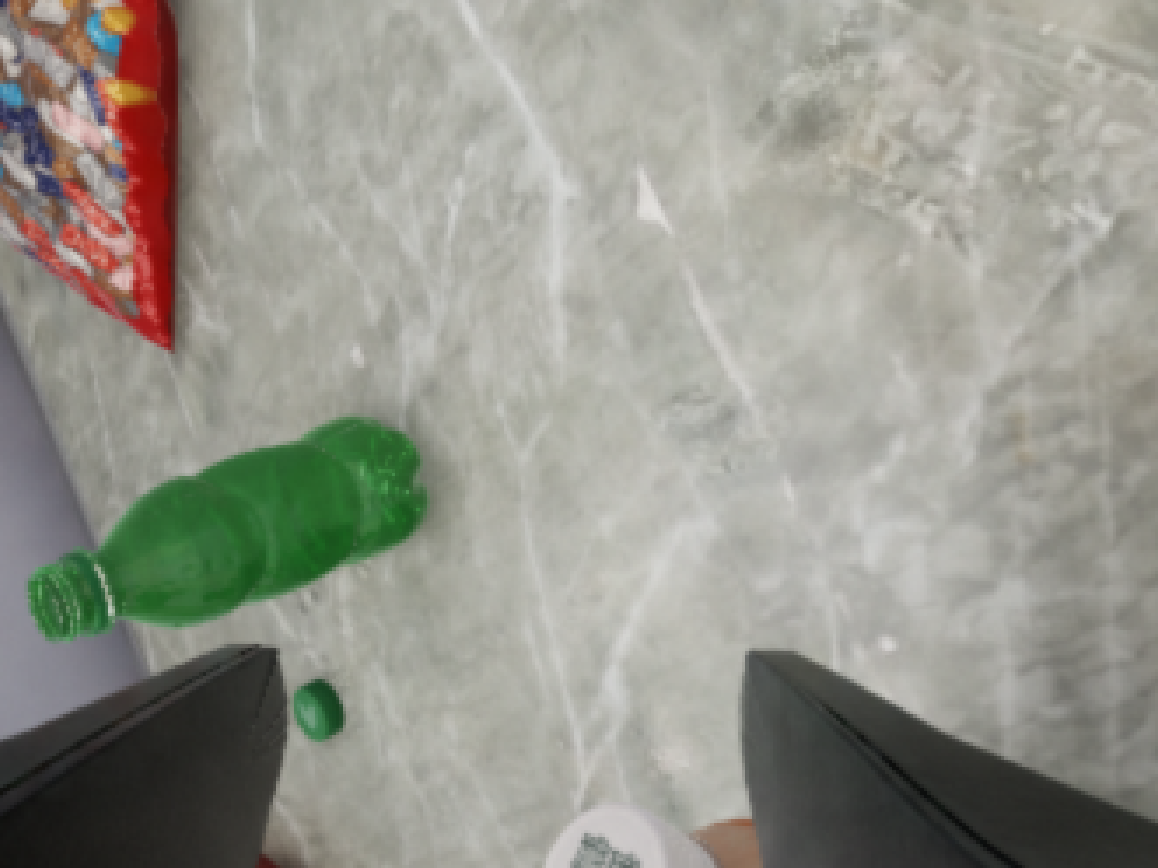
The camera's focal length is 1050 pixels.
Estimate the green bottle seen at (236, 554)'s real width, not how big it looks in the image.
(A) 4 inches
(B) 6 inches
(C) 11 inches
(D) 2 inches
D

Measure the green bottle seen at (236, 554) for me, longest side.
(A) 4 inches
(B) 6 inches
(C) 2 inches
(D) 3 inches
B

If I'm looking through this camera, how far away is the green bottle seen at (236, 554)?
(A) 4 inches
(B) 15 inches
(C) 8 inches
B

